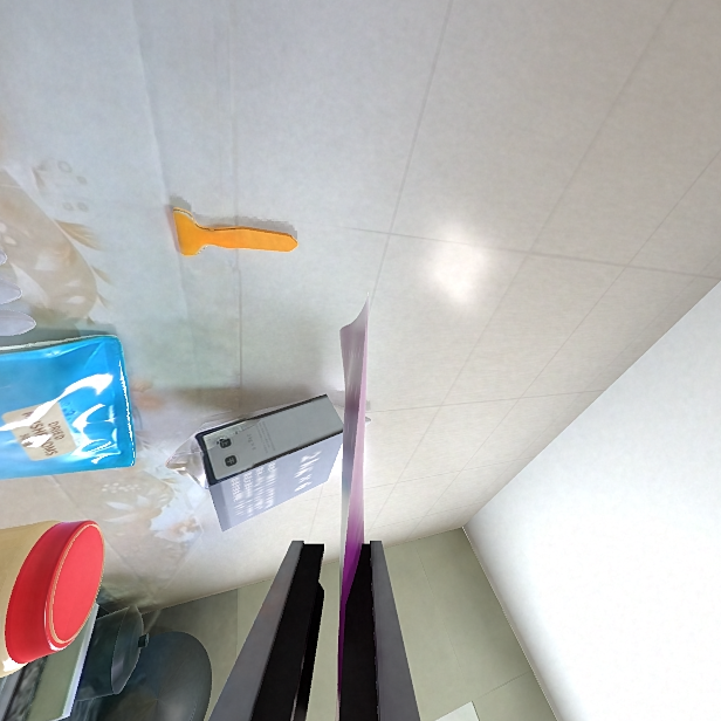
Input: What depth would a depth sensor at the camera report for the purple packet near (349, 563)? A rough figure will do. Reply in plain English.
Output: The depth of the purple packet near (349, 563) is 3 inches.
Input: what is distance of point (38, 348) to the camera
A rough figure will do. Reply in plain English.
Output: Point (38, 348) lies at roughly 15 inches from the camera.
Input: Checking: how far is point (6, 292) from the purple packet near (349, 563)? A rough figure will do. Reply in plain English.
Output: Taking depth into account, point (6, 292) and the purple packet near (349, 563) are 19 inches apart.
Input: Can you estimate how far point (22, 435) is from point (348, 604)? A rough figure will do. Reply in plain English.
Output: The distance of point (348, 604) from point (22, 435) is about 24 inches.
